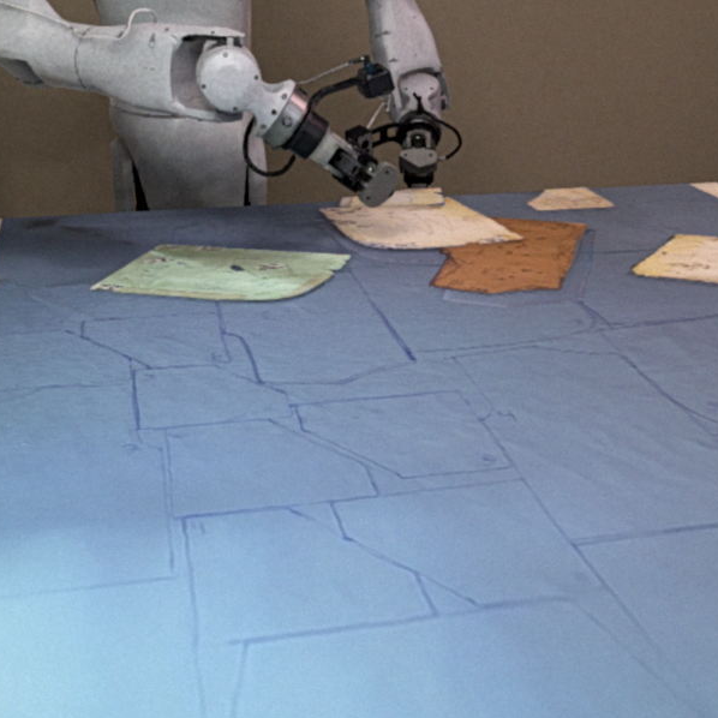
The point at [214, 514] nearer to the lens than the point at [466, 165]?
=> Yes.
Can you see whether the point at [554, 496] or the point at [363, 41] is farther from the camera?
=> The point at [363, 41].
Find the distance between the point at [605, 665] and the camera. Answer in cm.
=> 66.2 centimetres.
